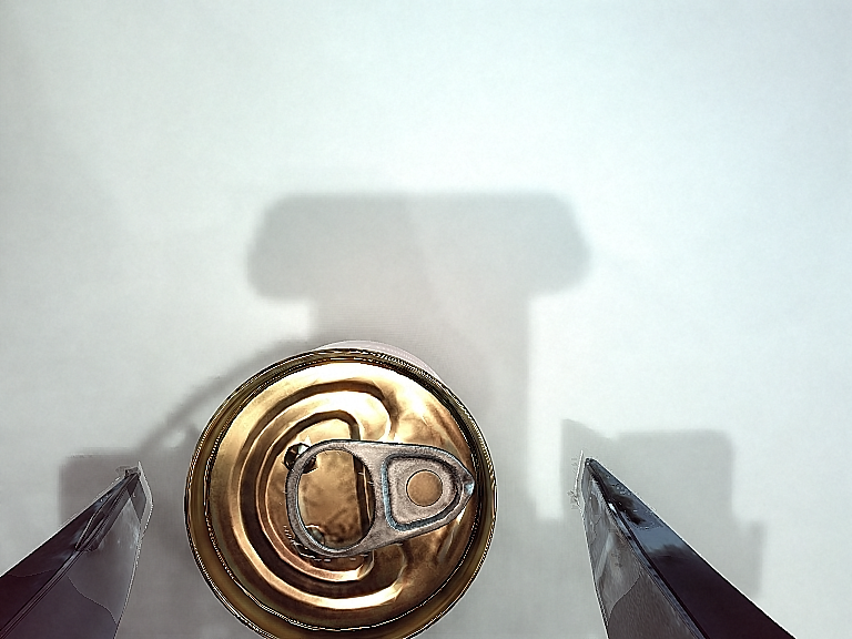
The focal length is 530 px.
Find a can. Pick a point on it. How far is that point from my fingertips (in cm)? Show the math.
Where the fingertips would meet: at (363, 493), depth ≈ 10.8 cm
Can: at (341, 537), depth ≈ 9.6 cm
Ahead = object depth − fingertip depth = 9.6 − 10.8 = -1.2 cm
Right of the fingertips ≈ -0.3 cm
Down from the fingertips ≈ 0.4 cm
Total distance = √(ahead² + right² + down²) = √((-1.2)² + (-0.3)² + 0.4²) = 1.3 cm
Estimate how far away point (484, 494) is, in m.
0.10
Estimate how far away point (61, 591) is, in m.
0.08
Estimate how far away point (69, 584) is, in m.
0.08
